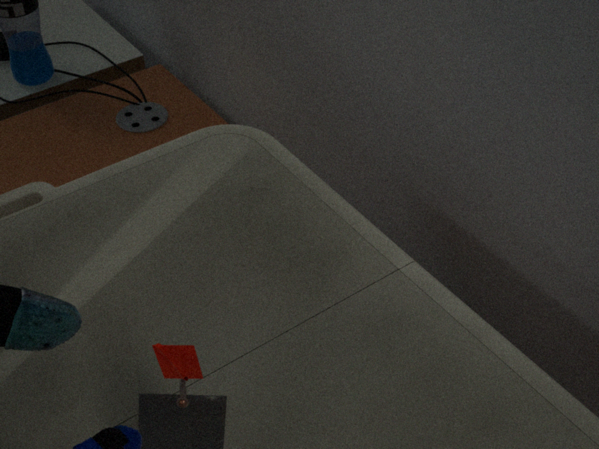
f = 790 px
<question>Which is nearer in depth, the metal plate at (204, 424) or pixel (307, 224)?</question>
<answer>The metal plate at (204, 424)</answer>
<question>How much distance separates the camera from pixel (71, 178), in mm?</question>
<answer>About 1105 millimeters</answer>
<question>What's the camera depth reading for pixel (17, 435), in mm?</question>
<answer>About 545 millimeters</answer>
